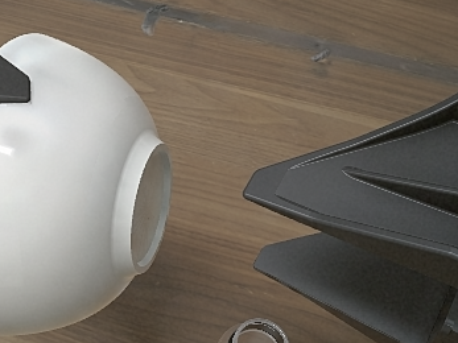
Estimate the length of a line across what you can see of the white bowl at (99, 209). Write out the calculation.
Real size ≈ 12.1 cm
Opposite edges: (18, 334), (88, 54)
Size in the image = √((88 - 18)² + (334 - 54)²) = 289 px
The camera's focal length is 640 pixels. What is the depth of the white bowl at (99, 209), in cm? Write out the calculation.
Distance = focal length × real size / size in the image = 640 × 12.1 / 289 = 26.8 cm
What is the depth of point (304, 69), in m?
0.608
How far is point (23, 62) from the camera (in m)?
0.257
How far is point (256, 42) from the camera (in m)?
0.624
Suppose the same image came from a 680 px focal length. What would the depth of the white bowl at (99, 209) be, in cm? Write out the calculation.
Distance = focal length × real size / size in the image = 680 × 12.1 / 289 = 28.5 cm
